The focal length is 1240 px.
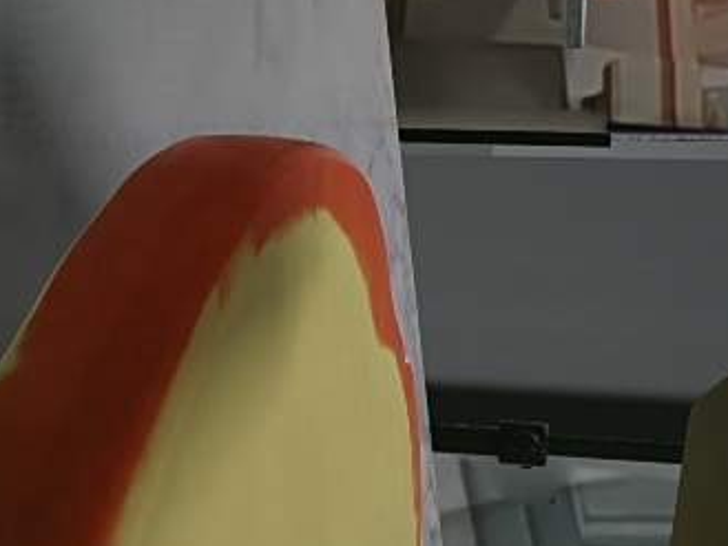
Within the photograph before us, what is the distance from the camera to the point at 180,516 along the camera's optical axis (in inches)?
2.81

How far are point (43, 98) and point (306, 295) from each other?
0.052 meters

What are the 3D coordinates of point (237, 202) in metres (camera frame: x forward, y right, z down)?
(0.081, -0.008, -0.005)

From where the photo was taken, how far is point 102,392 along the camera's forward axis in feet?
0.221

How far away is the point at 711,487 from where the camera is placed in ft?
0.230

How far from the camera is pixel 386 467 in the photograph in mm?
125

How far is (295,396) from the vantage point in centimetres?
9.3

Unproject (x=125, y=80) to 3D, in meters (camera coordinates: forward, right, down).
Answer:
(0.154, -0.030, -0.024)

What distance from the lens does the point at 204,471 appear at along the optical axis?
0.075 meters

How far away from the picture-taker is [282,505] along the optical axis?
0.092 m

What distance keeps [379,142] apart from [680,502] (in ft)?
0.847

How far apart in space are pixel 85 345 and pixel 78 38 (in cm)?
7.8

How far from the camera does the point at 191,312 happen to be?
73 mm

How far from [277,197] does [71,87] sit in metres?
0.061

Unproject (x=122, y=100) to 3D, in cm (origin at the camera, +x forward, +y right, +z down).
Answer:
(15.3, -3.0, -2.1)

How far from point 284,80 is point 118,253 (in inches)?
6.19

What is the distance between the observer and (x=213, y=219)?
0.079m
